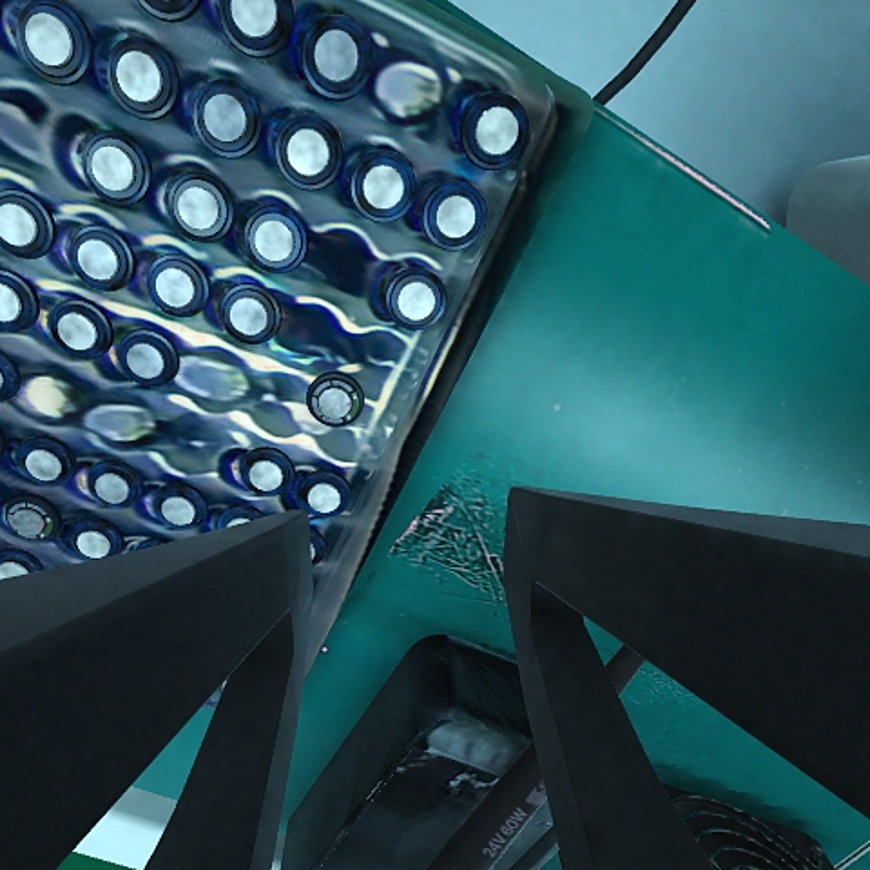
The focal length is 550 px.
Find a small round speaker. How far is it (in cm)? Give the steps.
Pixel: (328, 396)
Edges: (306, 399), (363, 399)
Size in the image = 363 - 306 = 57 px
Physical size ≈ 1.6 cm
Distance from the camera = focal length × physical size / size in the image = 550 × 1.6 / 57 = 15.4 cm
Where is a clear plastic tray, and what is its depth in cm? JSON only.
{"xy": [149, 426], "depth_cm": 15.6}
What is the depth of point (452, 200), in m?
0.131
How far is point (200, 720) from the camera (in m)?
0.220
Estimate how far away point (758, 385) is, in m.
0.168
